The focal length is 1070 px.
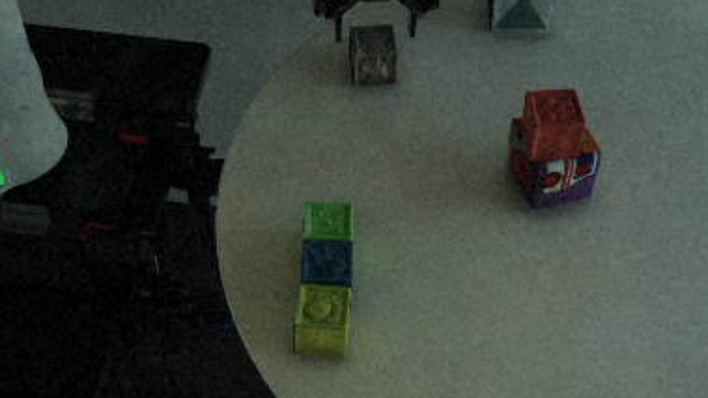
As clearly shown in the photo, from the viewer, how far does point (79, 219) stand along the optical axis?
1.300 metres

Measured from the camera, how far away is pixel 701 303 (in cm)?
117.6

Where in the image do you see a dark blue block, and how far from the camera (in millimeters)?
(325, 268), 1126 millimeters

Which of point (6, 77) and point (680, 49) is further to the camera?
point (680, 49)

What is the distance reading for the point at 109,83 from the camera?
58.20 inches

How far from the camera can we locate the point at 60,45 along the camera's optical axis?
152.6 cm

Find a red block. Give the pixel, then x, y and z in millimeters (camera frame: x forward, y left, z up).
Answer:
[544, 124], at (1163, -202, 79)

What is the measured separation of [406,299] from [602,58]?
47.2cm

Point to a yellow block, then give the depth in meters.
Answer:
(329, 312), 1.090 meters

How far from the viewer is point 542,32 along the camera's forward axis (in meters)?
1.452

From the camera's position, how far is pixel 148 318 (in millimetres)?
1312

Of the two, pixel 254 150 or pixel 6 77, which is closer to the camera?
pixel 6 77

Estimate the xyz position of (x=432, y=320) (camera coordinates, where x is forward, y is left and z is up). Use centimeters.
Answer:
(115.1, -8.3, -13.0)

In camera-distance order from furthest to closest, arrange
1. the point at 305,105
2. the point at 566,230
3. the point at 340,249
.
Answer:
the point at 305,105, the point at 566,230, the point at 340,249

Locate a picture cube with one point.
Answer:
[555, 189]

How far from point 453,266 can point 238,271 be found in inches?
9.40

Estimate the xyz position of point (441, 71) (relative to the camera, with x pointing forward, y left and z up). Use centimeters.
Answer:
(140.5, -11.2, 16.4)

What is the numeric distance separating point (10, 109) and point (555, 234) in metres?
0.640

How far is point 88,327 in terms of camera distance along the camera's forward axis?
1.211 metres

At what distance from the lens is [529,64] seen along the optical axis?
4.651ft

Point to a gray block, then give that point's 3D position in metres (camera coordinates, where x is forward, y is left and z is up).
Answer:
[380,58], at (1.356, -0.032, 0.175)

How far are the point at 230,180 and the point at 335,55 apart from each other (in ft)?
0.832
